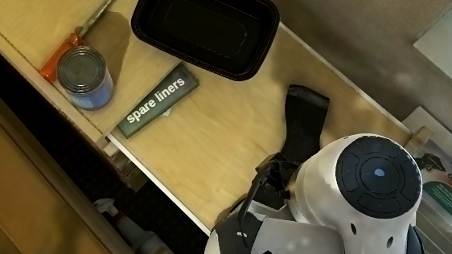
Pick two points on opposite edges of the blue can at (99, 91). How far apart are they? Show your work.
True span ≈ 6.9 cm
Opposite edges: (74, 104), (113, 84)
Span in pixels = sqrt((113 - 74)^2 + (104 - 84)^2) = 44 px
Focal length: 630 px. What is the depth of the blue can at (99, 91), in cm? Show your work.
Depth = focal length * true span / span in pixels = 630 * 6.9 / 44 = 98.8 cm
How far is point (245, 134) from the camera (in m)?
1.034
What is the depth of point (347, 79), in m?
1.049
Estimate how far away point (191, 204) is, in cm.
100.7
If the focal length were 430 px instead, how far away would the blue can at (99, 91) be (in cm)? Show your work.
Depth = focal length * true span / span in pixels = 430 * 6.9 / 44 = 67.4 cm
